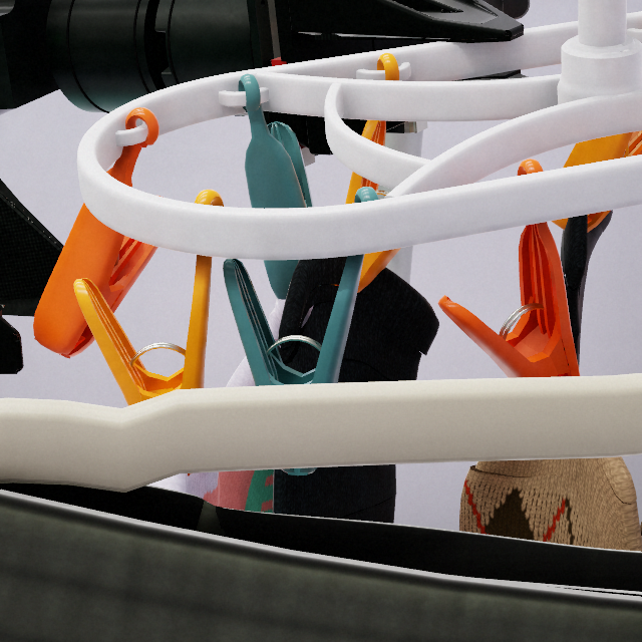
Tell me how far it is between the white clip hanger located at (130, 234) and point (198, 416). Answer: Close to 16.4 centimeters.
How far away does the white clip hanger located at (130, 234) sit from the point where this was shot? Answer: It's about 47.0 centimeters away.
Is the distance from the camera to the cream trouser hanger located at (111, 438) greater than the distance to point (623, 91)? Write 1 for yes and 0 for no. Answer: 0
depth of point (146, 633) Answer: Close to 31.5 centimeters.
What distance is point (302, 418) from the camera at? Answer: Estimated at 31.5 centimeters.
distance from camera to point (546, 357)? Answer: Somewhere near 49.1 centimeters.
